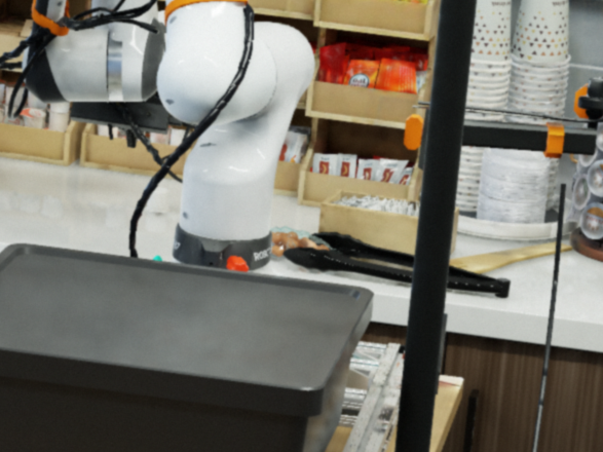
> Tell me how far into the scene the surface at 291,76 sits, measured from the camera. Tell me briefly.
It's about 3.77 metres away.
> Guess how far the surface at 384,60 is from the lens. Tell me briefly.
It's 4.42 metres away.
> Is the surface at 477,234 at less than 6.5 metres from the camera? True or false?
true
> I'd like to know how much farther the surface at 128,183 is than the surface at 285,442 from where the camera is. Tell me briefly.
The surface at 128,183 is farther by 1.29 metres.
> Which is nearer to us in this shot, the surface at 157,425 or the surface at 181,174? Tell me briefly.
The nearer one is the surface at 157,425.
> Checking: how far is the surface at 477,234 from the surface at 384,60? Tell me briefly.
approx 0.28 metres
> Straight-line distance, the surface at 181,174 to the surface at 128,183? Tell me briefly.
Roughly 0.08 metres in a straight line.
